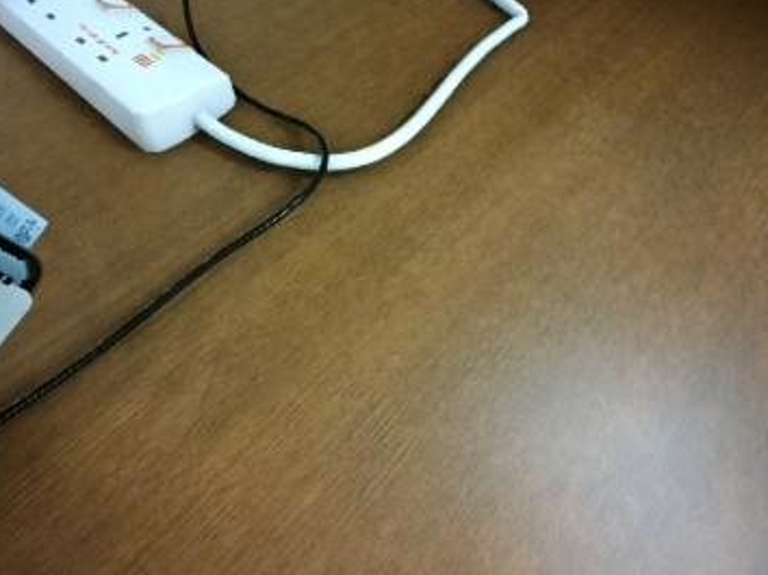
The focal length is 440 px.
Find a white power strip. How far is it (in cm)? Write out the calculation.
Location: (61, 5)
Edge pixels: (69, 85), (137, 8)
Size in pixels = sqrt((137 - 69)^2 + (85 - 8)^2) = 103 px
Real size ≈ 6.6 cm
Distance = focal length * real size / size in pixels = 440 * 6.6 / 103 = 28.2 cm
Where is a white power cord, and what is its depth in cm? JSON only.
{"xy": [508, 7], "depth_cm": 33.4}
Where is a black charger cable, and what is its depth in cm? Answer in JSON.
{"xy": [159, 302], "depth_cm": 19.0}
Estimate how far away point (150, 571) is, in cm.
15.8
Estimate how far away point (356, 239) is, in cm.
23.2
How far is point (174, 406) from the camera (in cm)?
18.6
